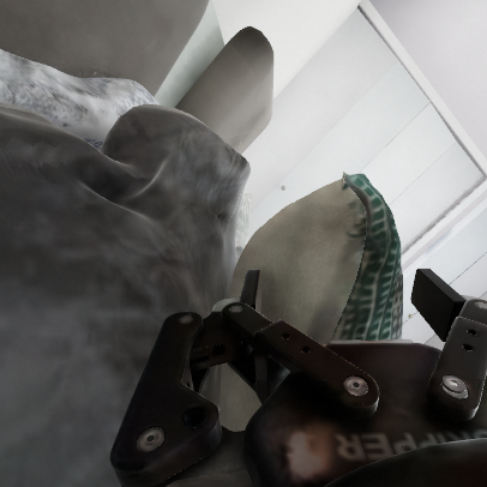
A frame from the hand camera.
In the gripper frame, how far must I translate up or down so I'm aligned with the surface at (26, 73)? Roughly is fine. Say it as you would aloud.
Twelve centimetres up.
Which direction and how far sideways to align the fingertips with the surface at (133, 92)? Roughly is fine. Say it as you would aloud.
Twenty-two centimetres to the left.
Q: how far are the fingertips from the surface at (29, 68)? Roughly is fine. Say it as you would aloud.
Thirty-three centimetres.
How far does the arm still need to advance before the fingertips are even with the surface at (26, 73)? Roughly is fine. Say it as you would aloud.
Sixteen centimetres.
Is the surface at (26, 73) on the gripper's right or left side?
Left.
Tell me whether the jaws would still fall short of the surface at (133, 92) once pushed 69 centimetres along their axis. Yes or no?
No.
